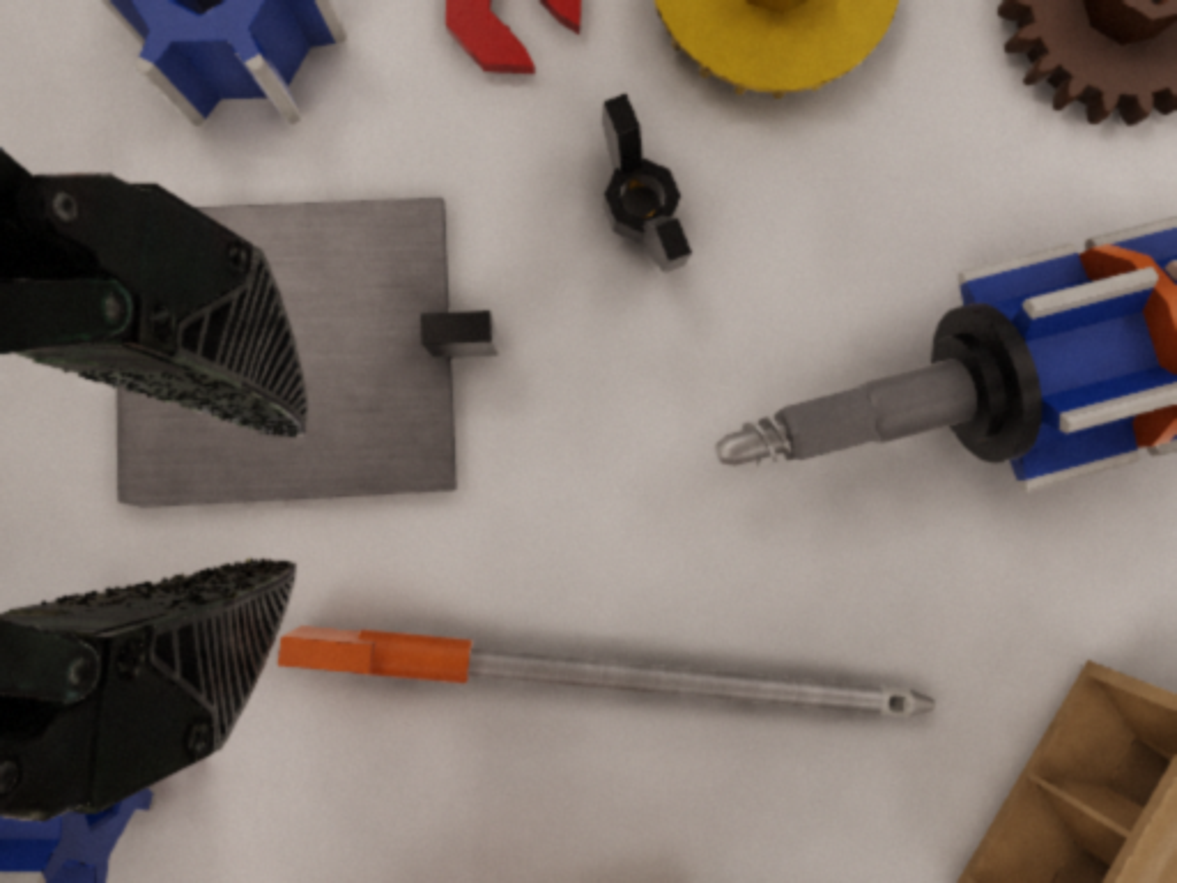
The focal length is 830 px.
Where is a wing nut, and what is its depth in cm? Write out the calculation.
Pixel: (628, 148)
Edges: (602, 109), (671, 270)
Apparent size = √((671 − 602)² + (270 − 109)²) = 175 px
Real size ≈ 5.8 cm
Depth = focal length × real size / apparent size = 830 × 5.8 / 175 = 27.5 cm
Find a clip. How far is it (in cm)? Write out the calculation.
Pixel: (467, 28)
Edges: (467, 54), (505, 25)
Apparent size = √((505 − 467)² + (54 − 25)²) = 48 px
Real size ≈ 1.7 cm
Depth = focal length × real size / apparent size = 830 × 1.7 / 48 = 29.4 cm
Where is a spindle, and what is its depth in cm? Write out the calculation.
Pixel: (458, 661)
Edges: (280, 644), (935, 705)
Apparent size = √((935 − 280)² + (705 − 644)²) = 658 px
Real size ≈ 21.1 cm
Depth = focal length × real size / apparent size = 830 × 21.1 / 658 = 26.6 cm
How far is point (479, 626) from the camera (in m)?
0.28
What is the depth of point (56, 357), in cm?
13.2
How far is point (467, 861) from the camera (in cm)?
27.5
